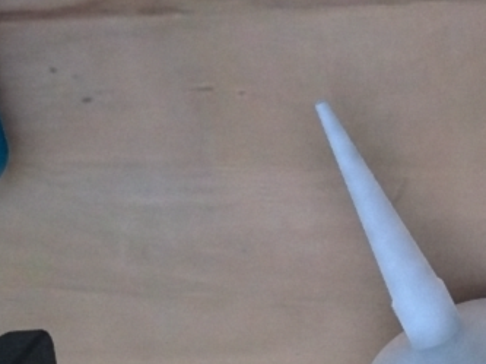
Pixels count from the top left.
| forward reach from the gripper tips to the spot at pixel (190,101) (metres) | 0.204 |
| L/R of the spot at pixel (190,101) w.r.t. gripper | left |
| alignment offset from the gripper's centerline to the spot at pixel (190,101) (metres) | left 0.043 / down 0.031 |
